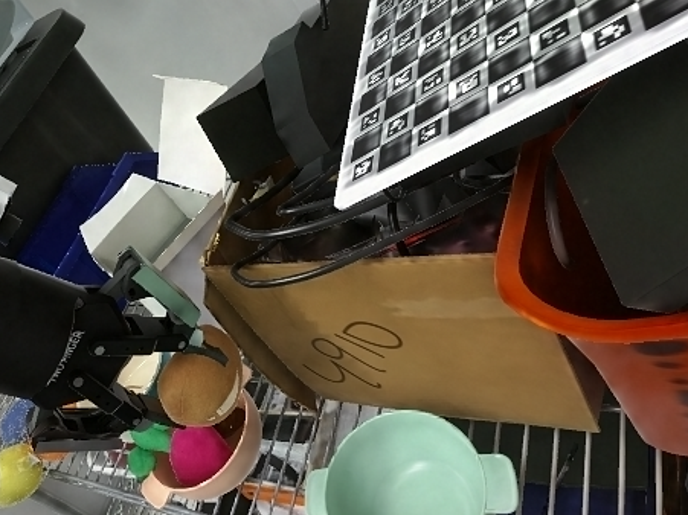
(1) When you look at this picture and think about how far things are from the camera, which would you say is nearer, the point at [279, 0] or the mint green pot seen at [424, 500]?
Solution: The mint green pot seen at [424, 500]
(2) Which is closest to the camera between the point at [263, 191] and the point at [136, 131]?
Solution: The point at [263, 191]
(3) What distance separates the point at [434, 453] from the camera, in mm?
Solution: Approximately 523 millimeters
